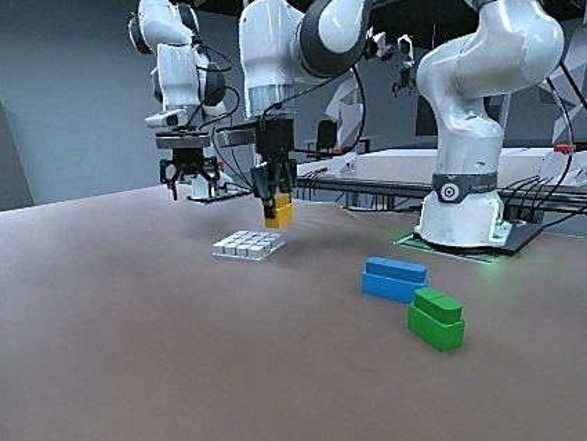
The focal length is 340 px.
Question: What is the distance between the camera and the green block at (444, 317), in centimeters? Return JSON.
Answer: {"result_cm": 40.3}

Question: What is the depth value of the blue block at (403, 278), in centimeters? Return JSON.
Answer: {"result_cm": 52.3}

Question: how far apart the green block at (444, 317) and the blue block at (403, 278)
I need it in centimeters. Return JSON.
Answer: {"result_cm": 12.3}

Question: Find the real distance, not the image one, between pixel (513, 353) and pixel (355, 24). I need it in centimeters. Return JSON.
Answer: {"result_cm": 48.4}

